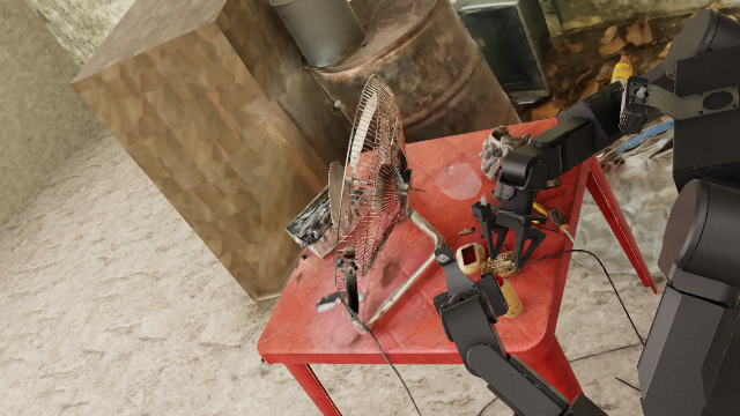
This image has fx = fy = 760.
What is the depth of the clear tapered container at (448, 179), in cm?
176.6
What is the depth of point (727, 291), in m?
0.93
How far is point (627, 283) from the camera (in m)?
2.21
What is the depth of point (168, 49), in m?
2.28
